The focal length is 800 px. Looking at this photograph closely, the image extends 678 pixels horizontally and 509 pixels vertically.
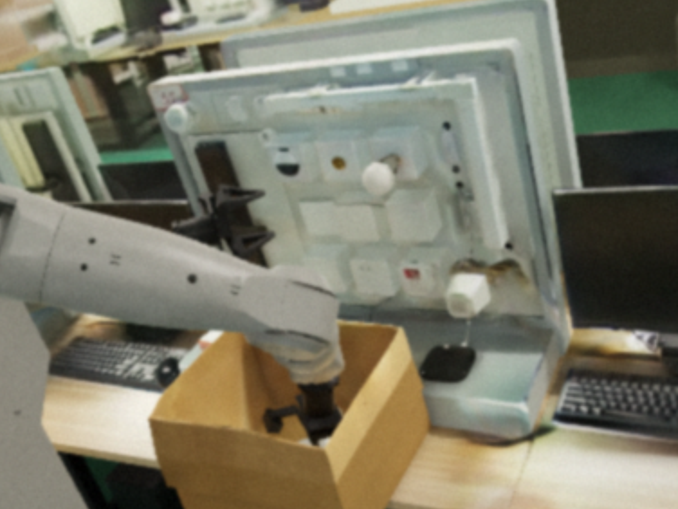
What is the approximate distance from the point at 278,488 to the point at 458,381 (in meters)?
0.412

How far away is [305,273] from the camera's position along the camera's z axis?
100.9 cm

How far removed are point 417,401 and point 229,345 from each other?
39.0 centimetres

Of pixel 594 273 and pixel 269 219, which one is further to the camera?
pixel 269 219

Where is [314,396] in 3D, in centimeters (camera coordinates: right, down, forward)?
(-4.3, 25.4, 146.2)

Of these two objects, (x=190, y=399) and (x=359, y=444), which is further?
(x=190, y=399)

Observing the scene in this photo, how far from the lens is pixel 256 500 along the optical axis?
4.532 ft

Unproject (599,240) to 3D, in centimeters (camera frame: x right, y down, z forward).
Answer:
(49.0, -2.5, 147.5)

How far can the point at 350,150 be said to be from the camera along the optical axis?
1.545m

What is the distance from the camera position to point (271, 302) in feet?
3.136

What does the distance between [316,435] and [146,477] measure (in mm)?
953

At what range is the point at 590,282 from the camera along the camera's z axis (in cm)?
152.9

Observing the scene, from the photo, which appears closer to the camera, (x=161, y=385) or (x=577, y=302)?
(x=577, y=302)

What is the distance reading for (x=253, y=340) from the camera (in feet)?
3.276

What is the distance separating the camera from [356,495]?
1316 millimetres

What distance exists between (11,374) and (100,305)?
12.78 inches

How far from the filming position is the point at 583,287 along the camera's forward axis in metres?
1.543
